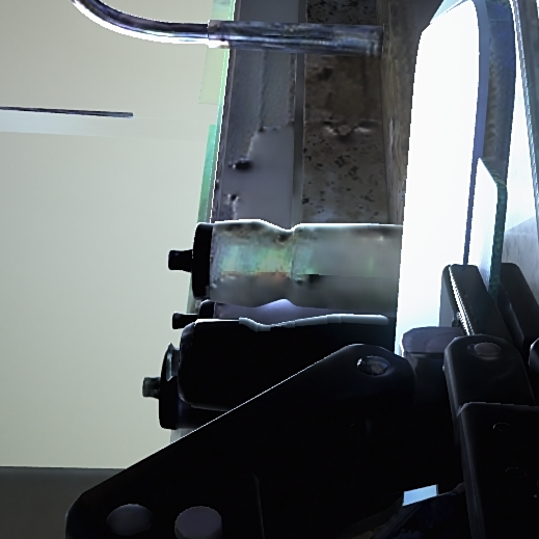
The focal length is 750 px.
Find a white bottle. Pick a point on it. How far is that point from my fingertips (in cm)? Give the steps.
Where the fingertips would meet: pixel (478, 299), depth ≈ 16.8 cm
White bottle: pixel (330, 269), depth ≈ 67.0 cm
Ahead = object depth − fingertip depth = 67.0 − 16.8 = 50.2 cm
Right of the fingertips ≈ -3.4 cm
Down from the fingertips ≈ 1.3 cm
Straight-line distance = √(ahead² + right² + down²) = √(50.2² + (-3.4)² + 1.3²) = 50.3 cm
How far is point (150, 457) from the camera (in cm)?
9.3
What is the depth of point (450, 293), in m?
0.155
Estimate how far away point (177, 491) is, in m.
0.088
